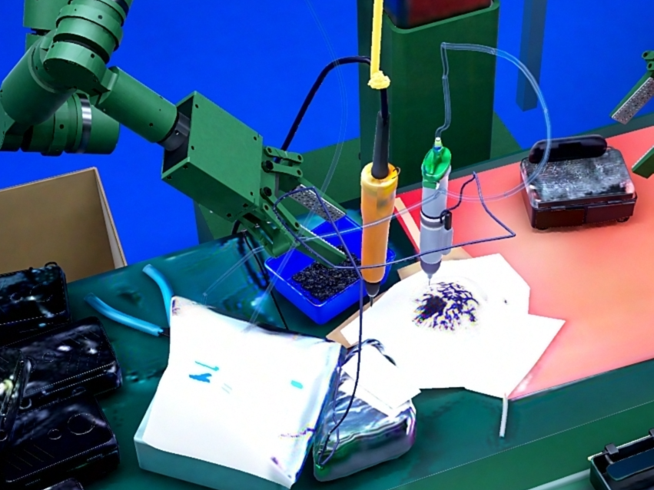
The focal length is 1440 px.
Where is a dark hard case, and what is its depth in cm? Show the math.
Location: (559, 196)
Endpoints: (573, 136), (581, 225)
Apparent size = √((581 − 573)² + (225 − 136)²) = 89 px
Real size ≈ 10.4 cm
Depth = focal length × real size ÷ apparent size = 1440 × 10.4 ÷ 89 = 168.3 cm
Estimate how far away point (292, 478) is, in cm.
138.4
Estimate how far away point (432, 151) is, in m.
1.427
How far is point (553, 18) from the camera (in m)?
3.152
